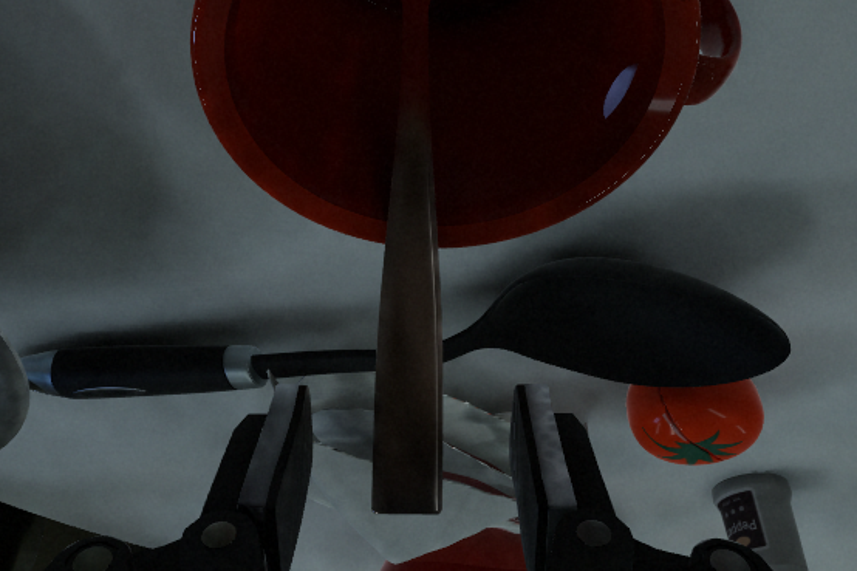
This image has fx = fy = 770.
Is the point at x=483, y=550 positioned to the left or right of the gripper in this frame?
right
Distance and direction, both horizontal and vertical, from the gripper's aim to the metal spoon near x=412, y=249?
right: 0.0 cm, up: 2.8 cm
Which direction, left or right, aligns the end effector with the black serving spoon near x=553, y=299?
right
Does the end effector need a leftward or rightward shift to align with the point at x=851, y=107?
right
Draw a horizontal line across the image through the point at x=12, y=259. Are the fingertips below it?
yes
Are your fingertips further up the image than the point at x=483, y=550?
yes
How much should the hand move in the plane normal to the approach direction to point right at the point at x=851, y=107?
right: 14.1 cm, up: 3.4 cm
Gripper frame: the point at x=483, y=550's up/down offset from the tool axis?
down: 26.8 cm
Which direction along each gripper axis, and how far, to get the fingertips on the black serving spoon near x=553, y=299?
right: 5.8 cm, down: 5.8 cm, forward: 14.6 cm
